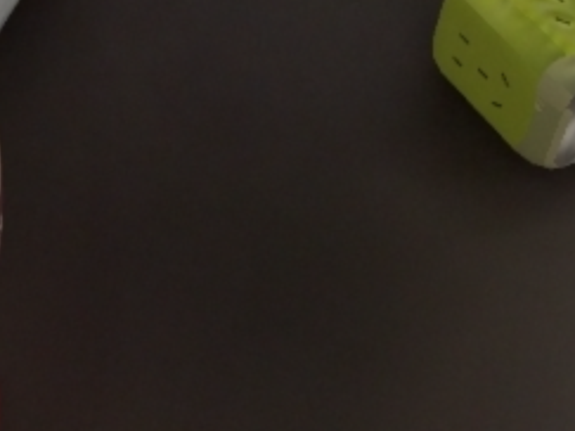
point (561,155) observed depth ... 637 mm
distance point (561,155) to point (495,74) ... 40 mm
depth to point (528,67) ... 620 mm
